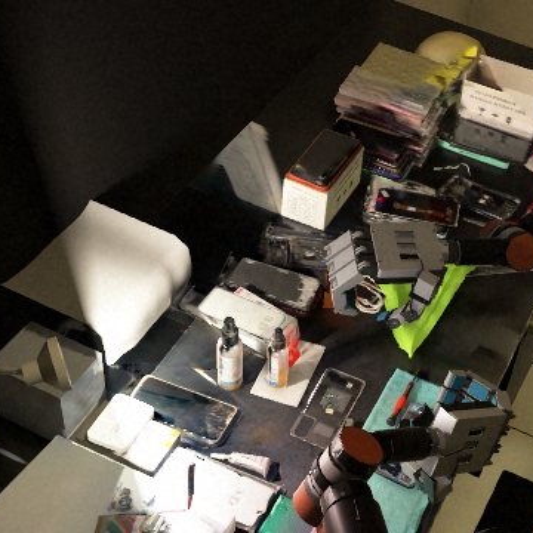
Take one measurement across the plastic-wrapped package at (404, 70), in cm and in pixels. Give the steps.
Physical span ≈ 19.3 cm
Edges: (367, 58), (451, 85)
Apparent span = √((451 - 367)² + (85 - 58)²) = 88 px
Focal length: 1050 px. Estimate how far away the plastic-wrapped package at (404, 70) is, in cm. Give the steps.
Distance = focal length × physical span / apparent span = 1050 × 19.3 / 88 = 230.3 cm
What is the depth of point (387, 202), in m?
2.072
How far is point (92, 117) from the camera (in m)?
1.667
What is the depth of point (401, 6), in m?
2.648
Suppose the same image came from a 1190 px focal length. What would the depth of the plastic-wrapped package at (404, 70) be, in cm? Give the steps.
Distance = focal length × physical span / apparent span = 1190 × 19.3 / 88 = 261.0 cm
